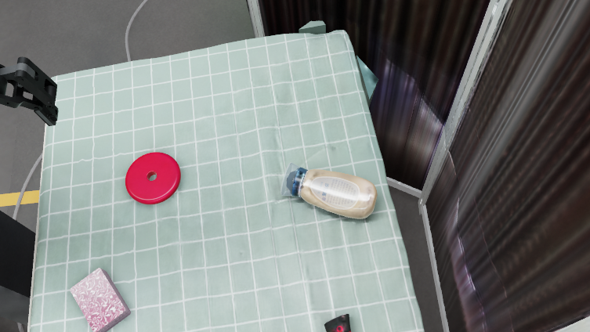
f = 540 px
Range to the beige sauce bottle @ [362, 196]? In mm, please. Use a full sentence.
The depth at the beige sauce bottle @ [362, 196] is 854 millimetres.
I'm checking: the red round disc @ [146, 164] further than 610 millimetres from the camera?
Yes.
Checking: how far is the spot at [390, 206] from my camera right now? In mm, please. Use a full sentence.
The camera is separated from the spot at [390, 206] by 896 millimetres.
Please verify whether the lens is less than 2000 millimetres from the spot at [244, 214].
Yes.
Which of these two is further from the camera: the spot at [201, 290], the spot at [133, 72]? Use a full sentence.
Between the spot at [201, 290] and the spot at [133, 72], the one lying at greater depth is the spot at [133, 72].
Looking at this photo, what's the depth of the spot at [47, 314]? In mm, please. Use a full sentence.
The spot at [47, 314] appears at a camera distance of 851 millimetres.
